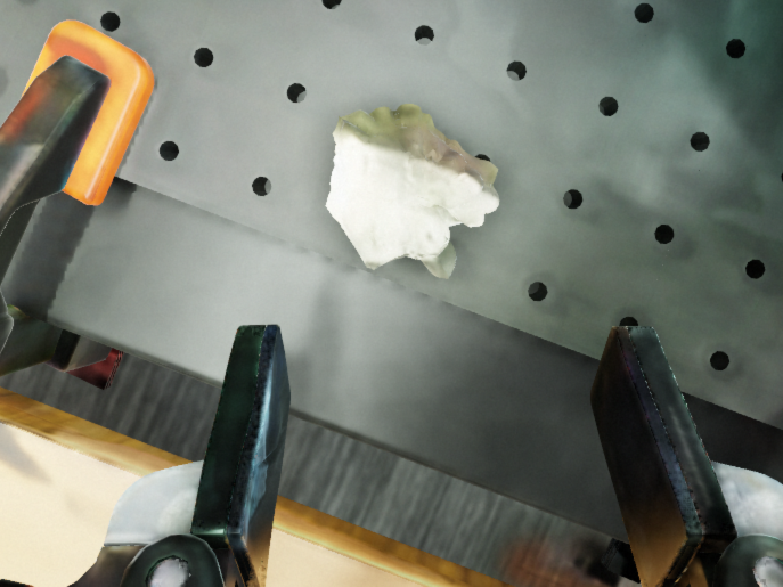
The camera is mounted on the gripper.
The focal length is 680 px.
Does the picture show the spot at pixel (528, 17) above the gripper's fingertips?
Yes.
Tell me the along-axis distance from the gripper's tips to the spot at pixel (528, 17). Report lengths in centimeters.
Roughly 8.8 cm.
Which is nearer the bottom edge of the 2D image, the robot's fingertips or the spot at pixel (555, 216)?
The robot's fingertips are nearer the bottom of the 2D image than the spot at pixel (555, 216).
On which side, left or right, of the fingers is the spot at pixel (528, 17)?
Easy: right.
